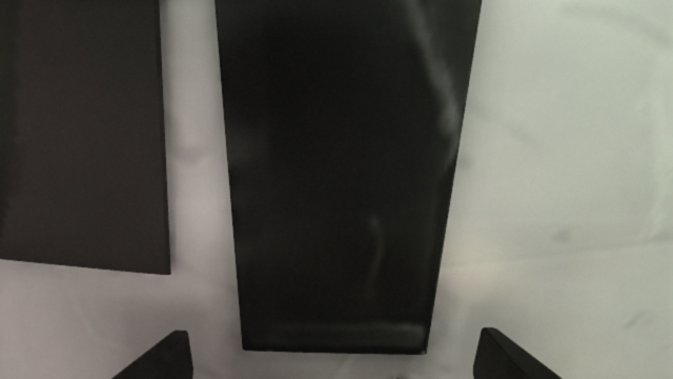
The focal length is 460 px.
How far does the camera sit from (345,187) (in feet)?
0.321

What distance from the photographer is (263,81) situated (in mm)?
88

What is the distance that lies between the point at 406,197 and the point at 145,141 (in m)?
0.055

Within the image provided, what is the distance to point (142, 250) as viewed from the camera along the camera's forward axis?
10.5 centimetres

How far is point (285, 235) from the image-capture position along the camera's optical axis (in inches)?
4.06

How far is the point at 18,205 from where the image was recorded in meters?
0.100

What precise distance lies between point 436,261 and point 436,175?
0.073 ft

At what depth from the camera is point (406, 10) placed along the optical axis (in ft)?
0.270

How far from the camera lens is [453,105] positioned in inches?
3.56

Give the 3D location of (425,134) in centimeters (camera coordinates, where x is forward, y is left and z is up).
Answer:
(9.3, -1.8, 1.1)

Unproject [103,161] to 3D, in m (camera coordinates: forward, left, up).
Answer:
(0.095, 0.048, 0.006)

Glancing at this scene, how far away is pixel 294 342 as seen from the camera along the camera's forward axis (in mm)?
117

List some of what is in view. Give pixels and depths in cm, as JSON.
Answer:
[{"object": "black strip", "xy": [389, 72], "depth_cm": 8.7}]

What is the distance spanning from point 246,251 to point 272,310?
1.8 centimetres

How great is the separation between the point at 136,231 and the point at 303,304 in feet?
0.138
